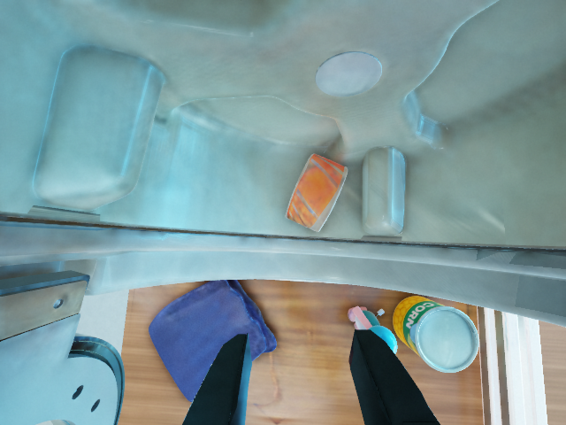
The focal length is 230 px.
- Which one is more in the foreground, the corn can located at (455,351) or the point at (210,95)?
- the point at (210,95)
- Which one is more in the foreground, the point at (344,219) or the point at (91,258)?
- the point at (91,258)
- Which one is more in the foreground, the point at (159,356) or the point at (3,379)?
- the point at (3,379)
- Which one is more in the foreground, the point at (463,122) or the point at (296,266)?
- the point at (463,122)
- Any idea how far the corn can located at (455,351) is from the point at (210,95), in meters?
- ~0.327 m
